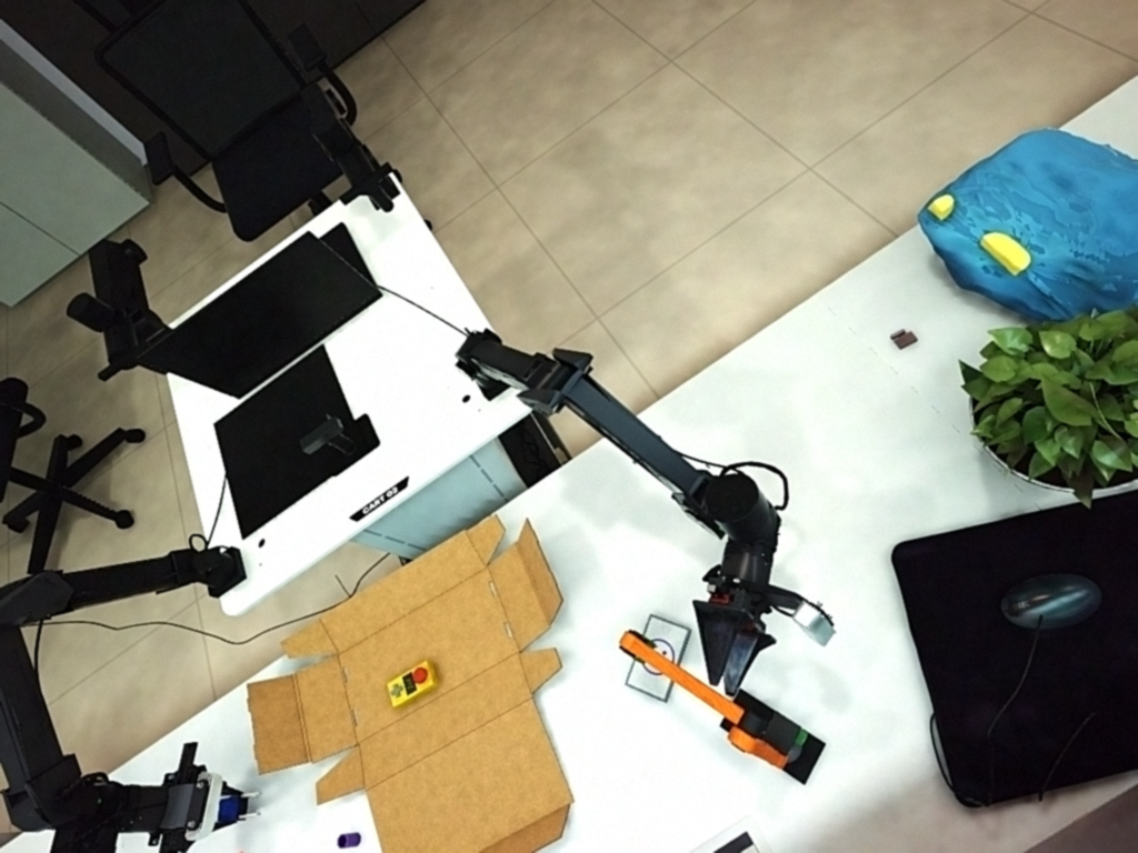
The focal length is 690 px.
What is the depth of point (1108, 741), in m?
0.709
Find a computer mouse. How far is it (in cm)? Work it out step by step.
Location: (1072, 594)
Endpoints: (1051, 574), (1051, 628)
Size in the image = 628 - 574 = 54 px
Physical size ≈ 5.9 cm
Distance = focal length * physical size / size in the image = 690 * 5.9 / 54 = 75.4 cm
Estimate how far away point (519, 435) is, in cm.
189.0
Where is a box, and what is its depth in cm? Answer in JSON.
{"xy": [478, 765], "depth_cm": 94.4}
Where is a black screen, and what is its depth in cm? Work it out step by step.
Location: (228, 332)
Endpoints: (185, 378), (361, 252)
Size in the image = sqrt((361 - 185)^2 + (378 - 252)^2) = 216 px
Physical size ≈ 43.6 cm
Distance = focal length * physical size / size in the image = 690 * 43.6 / 216 = 139.3 cm
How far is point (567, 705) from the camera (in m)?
0.947
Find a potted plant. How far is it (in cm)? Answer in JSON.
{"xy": [1086, 427], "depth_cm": 69.2}
